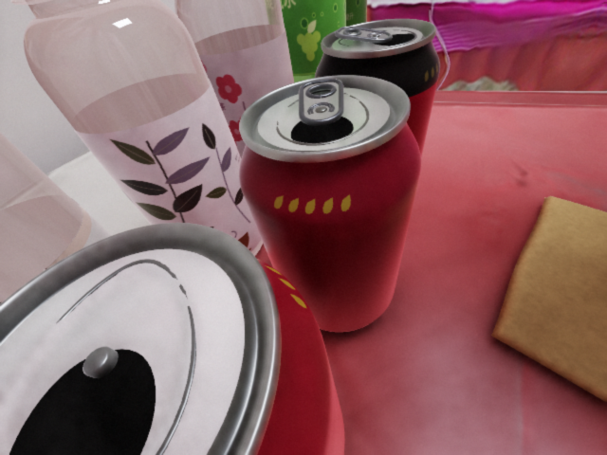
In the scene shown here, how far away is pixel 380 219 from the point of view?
3.21 inches

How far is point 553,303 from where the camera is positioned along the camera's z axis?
0.134 m

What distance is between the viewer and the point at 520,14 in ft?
2.486

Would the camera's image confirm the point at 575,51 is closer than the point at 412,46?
No

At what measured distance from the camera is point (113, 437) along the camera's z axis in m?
0.078

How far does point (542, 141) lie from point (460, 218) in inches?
5.10

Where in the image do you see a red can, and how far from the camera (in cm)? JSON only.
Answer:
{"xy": [323, 168], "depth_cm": 7.2}

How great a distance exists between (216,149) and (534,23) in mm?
1091

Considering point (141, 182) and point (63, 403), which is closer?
point (63, 403)

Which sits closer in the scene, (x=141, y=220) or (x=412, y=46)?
(x=412, y=46)

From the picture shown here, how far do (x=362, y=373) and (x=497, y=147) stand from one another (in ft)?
0.760

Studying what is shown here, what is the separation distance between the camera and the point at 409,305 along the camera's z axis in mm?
154

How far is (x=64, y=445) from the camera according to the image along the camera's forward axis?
0.209 ft

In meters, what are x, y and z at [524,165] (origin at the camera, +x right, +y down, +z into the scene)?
(0.182, -0.051, 0.218)

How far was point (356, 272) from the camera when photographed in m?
0.099

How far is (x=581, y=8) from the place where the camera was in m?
0.707

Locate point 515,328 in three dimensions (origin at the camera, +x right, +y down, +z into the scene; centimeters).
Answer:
(10.4, 4.9, 12.9)

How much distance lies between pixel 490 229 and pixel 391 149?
0.149 meters
